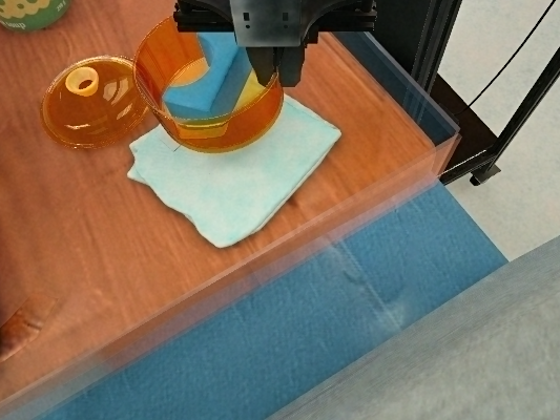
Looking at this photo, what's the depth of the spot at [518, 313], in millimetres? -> 182
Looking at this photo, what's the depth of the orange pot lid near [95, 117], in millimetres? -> 300
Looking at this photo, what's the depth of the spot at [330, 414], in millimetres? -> 200
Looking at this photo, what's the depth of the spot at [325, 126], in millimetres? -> 287
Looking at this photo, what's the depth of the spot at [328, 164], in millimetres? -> 284
